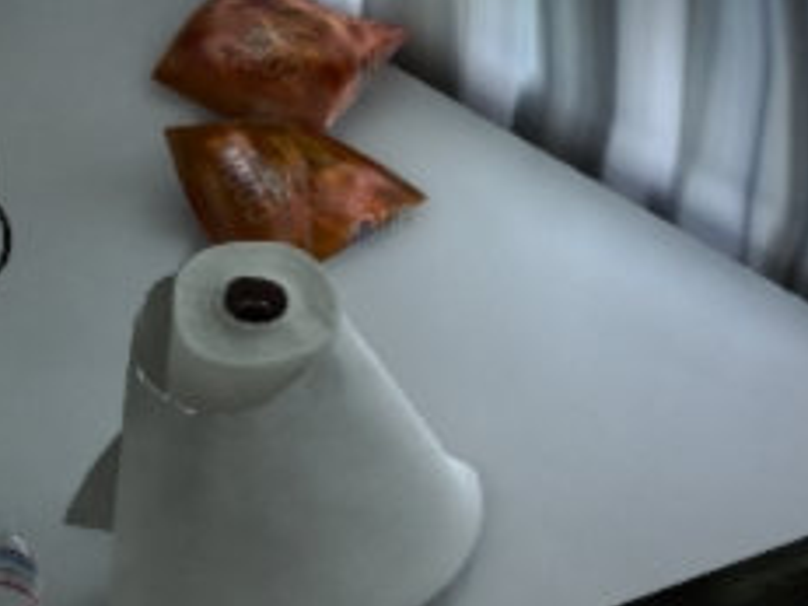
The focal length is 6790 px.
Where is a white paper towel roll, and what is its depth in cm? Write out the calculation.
Pixel: (299, 520)
Edges: (108, 578), (384, 371)
Size in the image = √((384 − 108)² + (578 − 371)²) = 345 px
Physical size ≈ 24.1 cm
Distance from the camera = focal length × physical size ÷ size in the image = 6790 × 24.1 ÷ 345 = 474.3 cm
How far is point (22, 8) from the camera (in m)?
5.005
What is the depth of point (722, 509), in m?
4.657
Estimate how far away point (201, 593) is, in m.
4.480
